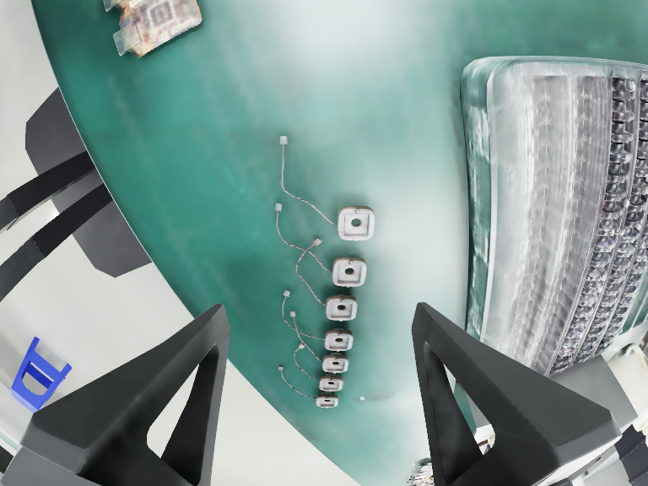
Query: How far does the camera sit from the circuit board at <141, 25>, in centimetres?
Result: roughly 13.9 centimetres
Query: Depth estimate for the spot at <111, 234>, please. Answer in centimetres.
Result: roughly 79.3 centimetres
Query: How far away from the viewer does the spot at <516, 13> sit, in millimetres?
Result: roughly 137 millimetres
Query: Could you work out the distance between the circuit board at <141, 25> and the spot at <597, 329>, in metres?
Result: roughly 0.468 metres
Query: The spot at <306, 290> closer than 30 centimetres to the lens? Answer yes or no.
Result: yes
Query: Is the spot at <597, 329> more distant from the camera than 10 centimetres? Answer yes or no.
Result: yes
